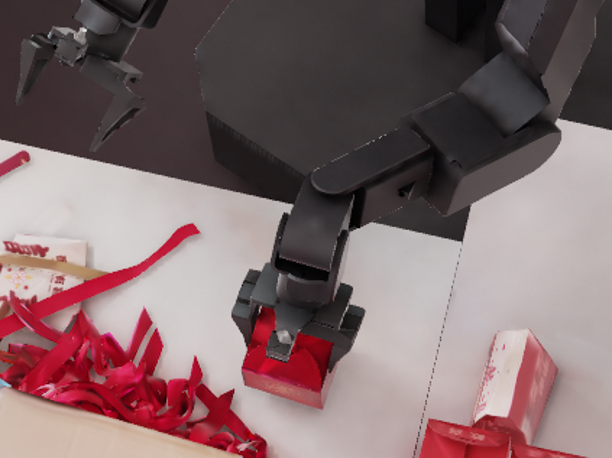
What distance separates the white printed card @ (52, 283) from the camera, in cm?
Its depth is about 408 cm.
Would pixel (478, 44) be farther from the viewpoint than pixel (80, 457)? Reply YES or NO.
YES.
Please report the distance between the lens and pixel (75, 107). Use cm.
I'd say 493 cm.
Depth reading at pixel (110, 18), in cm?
Estimated at 396 cm.
